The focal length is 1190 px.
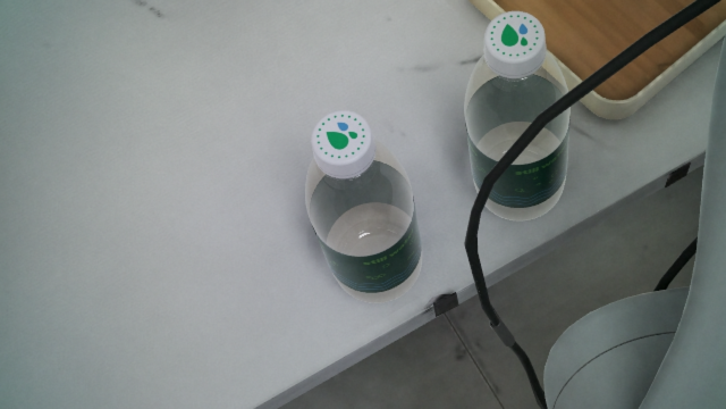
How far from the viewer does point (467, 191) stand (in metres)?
0.79

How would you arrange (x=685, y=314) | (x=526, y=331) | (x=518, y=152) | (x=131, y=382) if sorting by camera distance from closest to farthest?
(x=685, y=314) < (x=518, y=152) < (x=131, y=382) < (x=526, y=331)

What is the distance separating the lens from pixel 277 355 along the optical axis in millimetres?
761

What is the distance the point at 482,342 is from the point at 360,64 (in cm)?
53.7

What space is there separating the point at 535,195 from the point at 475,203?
0.852ft

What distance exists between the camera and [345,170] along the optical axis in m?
0.60

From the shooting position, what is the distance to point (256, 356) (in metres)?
0.76

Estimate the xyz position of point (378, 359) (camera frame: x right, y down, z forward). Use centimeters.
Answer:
(1.7, 16.9, 130.1)

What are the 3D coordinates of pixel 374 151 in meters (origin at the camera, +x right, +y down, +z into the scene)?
(0.006, -0.027, 0.613)

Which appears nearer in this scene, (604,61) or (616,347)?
(616,347)

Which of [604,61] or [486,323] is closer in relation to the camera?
[604,61]

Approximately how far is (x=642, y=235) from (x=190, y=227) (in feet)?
2.20

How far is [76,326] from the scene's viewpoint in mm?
784

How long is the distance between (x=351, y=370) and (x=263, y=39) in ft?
1.77

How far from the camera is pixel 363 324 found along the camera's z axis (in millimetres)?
762

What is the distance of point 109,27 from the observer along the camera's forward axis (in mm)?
873

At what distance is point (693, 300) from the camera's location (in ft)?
1.33
